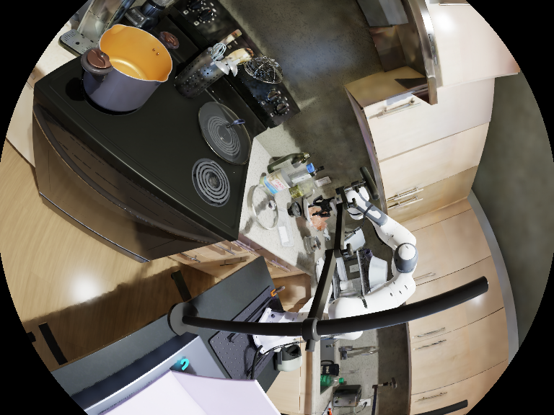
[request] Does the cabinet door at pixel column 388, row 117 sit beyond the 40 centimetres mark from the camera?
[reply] Yes
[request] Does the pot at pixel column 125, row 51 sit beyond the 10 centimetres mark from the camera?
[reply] Yes
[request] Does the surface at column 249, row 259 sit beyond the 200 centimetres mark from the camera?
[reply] No
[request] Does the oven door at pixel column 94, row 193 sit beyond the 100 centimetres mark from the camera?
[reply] No
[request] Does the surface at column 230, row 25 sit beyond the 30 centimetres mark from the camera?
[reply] Yes
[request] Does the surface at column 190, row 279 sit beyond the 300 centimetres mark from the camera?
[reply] No
